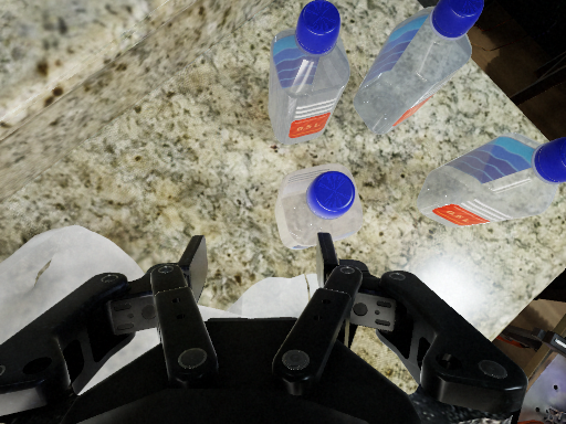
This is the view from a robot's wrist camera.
<question>With a tolerance of 5 cm, is the gripper pointed at the bottle near 305,110?</question>
<answer>no</answer>
<question>Work out how the tool tip must move in its own frame to touch point 72,44.</question>
<answer>17 cm to the left, then 12 cm up, then 15 cm forward</answer>
<question>Robot, is point 350,10 under 64 cm from your finger tips?</question>
<answer>yes</answer>
<question>What is the remaining forward travel for the fingers to reach the bottle near 305,110?</question>
<answer>about 16 cm</answer>
<question>How far ahead of your fingertips is point 38,170, counting only the way the gripper faces?</question>
<answer>about 21 cm</answer>
<question>Relative to where the hand is now, is point 38,170 left or right?</question>
<answer>left</answer>
